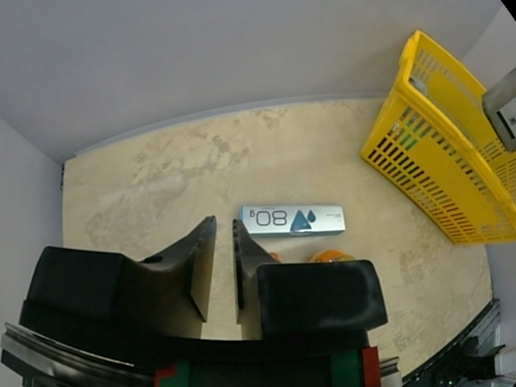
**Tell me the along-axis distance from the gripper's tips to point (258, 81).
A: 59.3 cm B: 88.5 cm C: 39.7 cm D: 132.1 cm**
C

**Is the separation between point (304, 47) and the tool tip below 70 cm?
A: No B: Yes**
B

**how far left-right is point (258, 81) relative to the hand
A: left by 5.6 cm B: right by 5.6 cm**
B

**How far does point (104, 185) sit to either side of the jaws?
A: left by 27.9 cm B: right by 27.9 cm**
A

